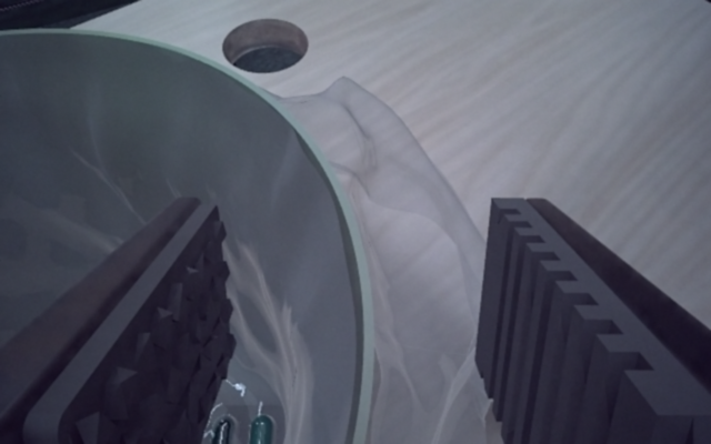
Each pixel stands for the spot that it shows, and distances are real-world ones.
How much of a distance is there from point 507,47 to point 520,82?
0.031 meters

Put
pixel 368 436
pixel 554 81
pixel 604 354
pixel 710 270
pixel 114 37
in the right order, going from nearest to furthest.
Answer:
pixel 604 354
pixel 114 37
pixel 368 436
pixel 710 270
pixel 554 81

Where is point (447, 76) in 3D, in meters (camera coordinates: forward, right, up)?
(0.297, 0.052, 0.083)

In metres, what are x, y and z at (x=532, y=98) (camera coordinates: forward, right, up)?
(0.288, 0.097, 0.068)

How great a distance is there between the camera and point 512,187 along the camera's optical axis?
0.253 metres

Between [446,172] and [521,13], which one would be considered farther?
[521,13]

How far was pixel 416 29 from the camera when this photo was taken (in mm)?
320

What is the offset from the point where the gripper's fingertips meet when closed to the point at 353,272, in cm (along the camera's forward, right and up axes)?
(0.9, -0.1, 0.1)

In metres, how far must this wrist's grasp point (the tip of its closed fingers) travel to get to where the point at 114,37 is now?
0.075

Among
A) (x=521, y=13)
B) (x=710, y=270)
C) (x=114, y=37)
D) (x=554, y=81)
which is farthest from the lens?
(x=521, y=13)

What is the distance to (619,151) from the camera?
0.267 meters

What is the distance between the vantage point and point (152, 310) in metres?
0.044

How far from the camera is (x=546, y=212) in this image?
0.060 meters

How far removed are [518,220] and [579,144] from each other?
9.31 inches

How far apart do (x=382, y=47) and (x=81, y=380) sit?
0.301 m

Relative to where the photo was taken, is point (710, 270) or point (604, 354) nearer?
point (604, 354)

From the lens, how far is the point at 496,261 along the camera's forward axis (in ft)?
0.205

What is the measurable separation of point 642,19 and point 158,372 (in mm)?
374

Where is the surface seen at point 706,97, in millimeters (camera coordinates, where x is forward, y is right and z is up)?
(291, 194, 69)

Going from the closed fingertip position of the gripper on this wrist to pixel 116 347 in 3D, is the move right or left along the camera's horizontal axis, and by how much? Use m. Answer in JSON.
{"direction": "left", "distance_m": 0.018}

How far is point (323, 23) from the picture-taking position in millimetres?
322

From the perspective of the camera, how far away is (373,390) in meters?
0.198

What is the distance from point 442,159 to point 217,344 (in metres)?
0.213

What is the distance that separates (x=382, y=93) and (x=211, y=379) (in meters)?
0.245

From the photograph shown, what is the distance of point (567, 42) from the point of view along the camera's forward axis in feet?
1.036

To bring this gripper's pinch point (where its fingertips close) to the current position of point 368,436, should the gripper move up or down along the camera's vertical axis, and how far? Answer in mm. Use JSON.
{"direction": "down", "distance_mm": 69}

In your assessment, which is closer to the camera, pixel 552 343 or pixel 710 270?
pixel 552 343
